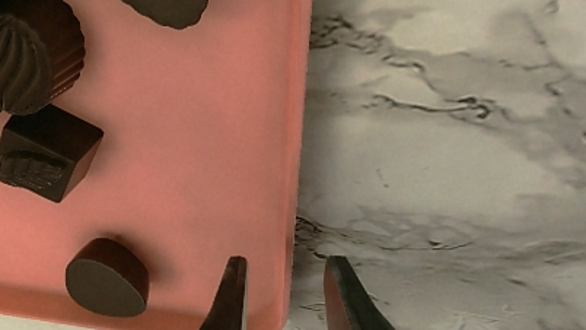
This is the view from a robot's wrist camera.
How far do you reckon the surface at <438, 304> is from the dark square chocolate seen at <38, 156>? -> 156mm
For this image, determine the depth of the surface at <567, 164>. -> 135mm
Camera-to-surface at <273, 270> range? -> 176mm
